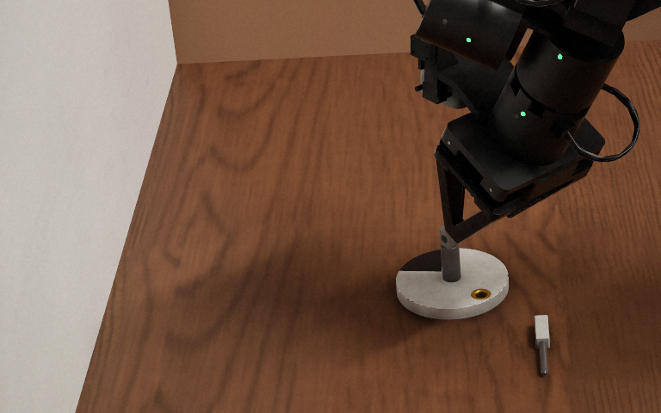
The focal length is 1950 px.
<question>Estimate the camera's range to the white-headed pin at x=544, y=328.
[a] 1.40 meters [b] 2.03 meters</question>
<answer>[a] 1.40 meters</answer>
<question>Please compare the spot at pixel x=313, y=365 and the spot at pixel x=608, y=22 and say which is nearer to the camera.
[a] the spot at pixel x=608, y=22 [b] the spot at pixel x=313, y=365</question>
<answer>[a] the spot at pixel x=608, y=22</answer>
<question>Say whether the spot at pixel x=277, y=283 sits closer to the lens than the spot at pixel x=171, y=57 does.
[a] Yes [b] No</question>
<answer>[a] Yes</answer>
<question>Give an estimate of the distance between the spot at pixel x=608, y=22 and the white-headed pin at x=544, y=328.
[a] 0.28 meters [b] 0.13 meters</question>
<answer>[a] 0.28 meters</answer>
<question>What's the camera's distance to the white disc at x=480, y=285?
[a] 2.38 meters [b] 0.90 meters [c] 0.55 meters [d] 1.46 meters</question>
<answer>[d] 1.46 meters</answer>
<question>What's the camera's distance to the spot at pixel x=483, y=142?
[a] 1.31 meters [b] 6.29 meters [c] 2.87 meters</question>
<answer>[a] 1.31 meters</answer>
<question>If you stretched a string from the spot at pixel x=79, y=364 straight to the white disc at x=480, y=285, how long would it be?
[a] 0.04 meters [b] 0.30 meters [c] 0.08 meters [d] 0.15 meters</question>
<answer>[b] 0.30 meters</answer>
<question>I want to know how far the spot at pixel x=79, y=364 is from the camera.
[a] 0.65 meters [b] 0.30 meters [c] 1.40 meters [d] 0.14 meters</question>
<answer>[c] 1.40 meters</answer>
